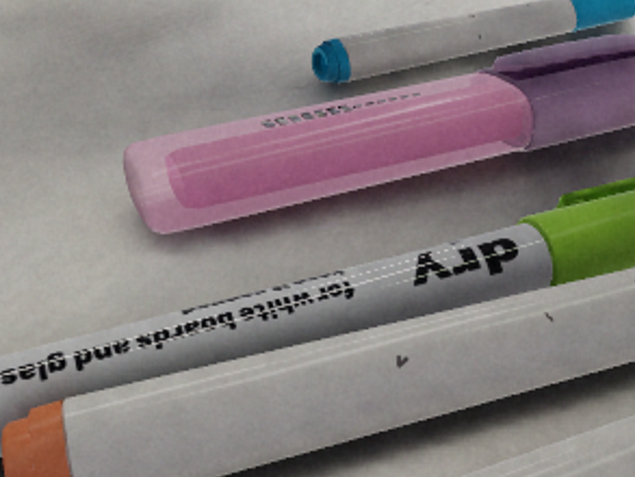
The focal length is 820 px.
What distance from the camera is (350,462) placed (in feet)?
0.314

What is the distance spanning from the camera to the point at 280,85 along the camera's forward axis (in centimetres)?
22.1

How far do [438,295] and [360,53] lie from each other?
0.121 meters

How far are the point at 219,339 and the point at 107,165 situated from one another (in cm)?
8.6

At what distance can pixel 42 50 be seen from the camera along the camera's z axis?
259 millimetres

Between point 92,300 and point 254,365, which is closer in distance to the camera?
point 254,365

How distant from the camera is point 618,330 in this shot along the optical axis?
10.0 cm

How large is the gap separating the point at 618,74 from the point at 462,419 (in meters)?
0.102

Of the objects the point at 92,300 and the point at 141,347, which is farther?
the point at 92,300

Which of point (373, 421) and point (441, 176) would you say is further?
point (441, 176)

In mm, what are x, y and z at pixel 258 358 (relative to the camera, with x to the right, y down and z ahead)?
(-6, 13, 94)

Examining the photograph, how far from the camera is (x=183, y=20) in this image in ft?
0.951

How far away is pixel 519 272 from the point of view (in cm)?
11.3

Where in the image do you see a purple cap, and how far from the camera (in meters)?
[616,72], 0.169 meters

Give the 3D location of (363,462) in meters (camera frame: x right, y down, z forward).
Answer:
(0.006, 0.026, 0.096)

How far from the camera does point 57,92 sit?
0.223 metres

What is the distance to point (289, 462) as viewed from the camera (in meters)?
0.097

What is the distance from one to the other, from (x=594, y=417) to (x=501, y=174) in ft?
0.244
